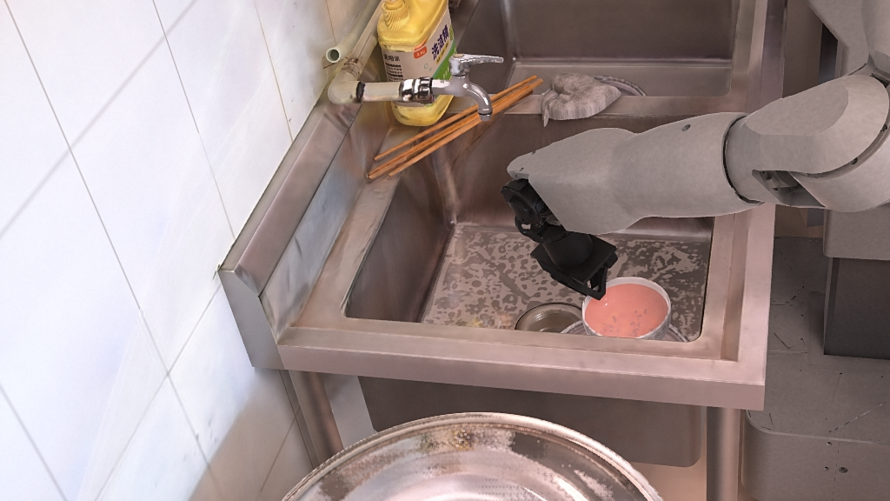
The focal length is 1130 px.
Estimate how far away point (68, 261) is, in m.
1.05
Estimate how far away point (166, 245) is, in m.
1.21
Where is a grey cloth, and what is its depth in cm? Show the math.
Location: (580, 101)
Endpoints: (541, 102), (614, 86)
Size in the image = √((614 - 541)² + (102 - 86)²) = 75 px
Real size ≈ 11.1 cm
Depth = focal length × real size / size in the image = 1130 × 11.1 / 75 = 167.2 cm
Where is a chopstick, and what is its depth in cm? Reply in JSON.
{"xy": [471, 124], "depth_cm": 168.6}
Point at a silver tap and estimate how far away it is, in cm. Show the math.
Location: (462, 88)
Endpoints: (443, 80), (492, 106)
Size in the image = √((492 - 443)² + (106 - 80)²) = 55 px
Real size ≈ 7.4 cm
Depth = focal length × real size / size in the image = 1130 × 7.4 / 55 = 152.0 cm
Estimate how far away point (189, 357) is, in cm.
127.8
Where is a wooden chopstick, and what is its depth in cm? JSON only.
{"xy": [470, 116], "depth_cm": 170.9}
